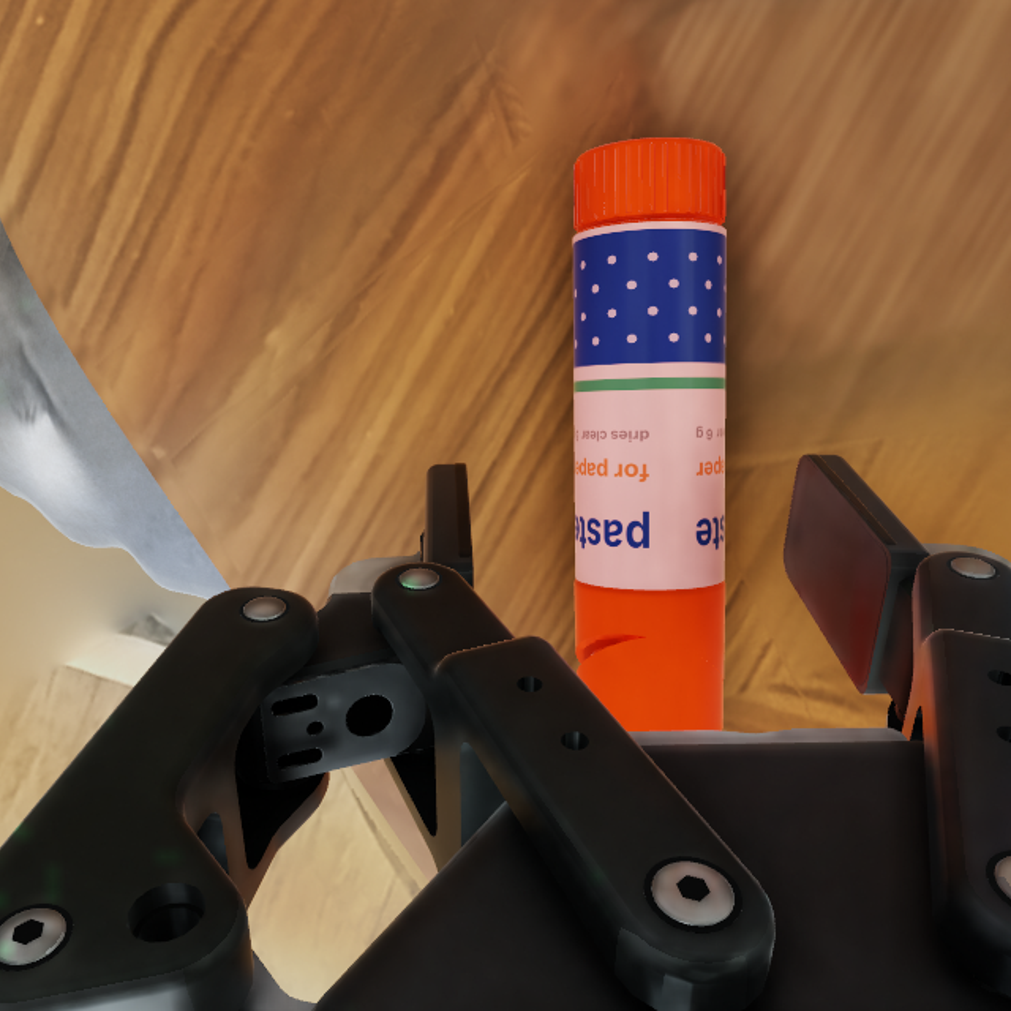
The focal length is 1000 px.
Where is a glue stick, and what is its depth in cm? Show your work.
Location: (642, 239)
Edges: (650, 137), (650, 636)
Size in the image = 636 - 137 = 499 px
Actual size: about 8.5 cm
Depth = focal length * actual size / size in the image = 1000 * 8.5 / 499 = 17.0 cm
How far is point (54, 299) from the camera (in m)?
0.201
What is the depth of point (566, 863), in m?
0.078
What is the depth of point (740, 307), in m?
0.197
